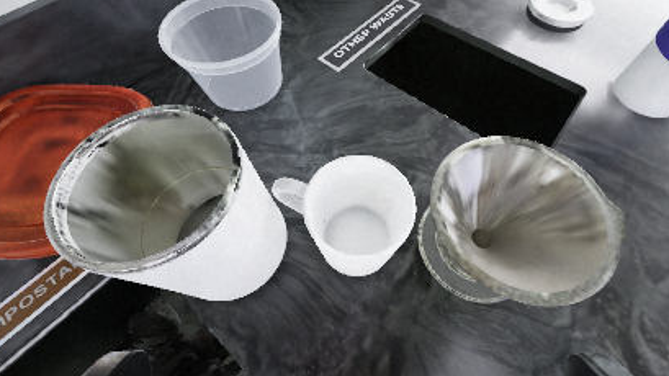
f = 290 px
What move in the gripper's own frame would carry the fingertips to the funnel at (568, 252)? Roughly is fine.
14 cm to the right; 3 cm down; 11 cm forward
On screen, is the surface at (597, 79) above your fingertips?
yes
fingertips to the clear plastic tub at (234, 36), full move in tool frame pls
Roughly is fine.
14 cm to the left; 16 cm up; 30 cm forward
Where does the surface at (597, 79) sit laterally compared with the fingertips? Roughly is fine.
30 cm to the right
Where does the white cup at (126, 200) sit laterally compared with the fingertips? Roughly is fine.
14 cm to the left
